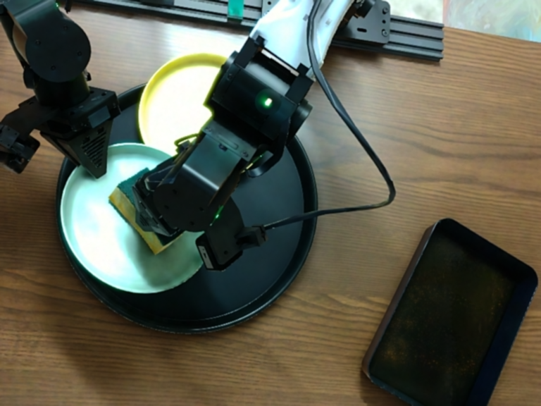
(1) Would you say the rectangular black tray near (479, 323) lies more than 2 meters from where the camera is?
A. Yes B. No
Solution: B
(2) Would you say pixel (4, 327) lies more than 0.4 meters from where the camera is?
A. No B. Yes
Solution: B
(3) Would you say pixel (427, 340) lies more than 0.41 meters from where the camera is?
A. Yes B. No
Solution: A
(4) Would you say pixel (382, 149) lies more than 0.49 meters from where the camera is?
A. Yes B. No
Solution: A
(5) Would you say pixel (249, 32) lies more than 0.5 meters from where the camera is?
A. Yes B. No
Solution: A
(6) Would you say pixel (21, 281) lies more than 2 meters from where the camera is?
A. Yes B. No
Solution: B
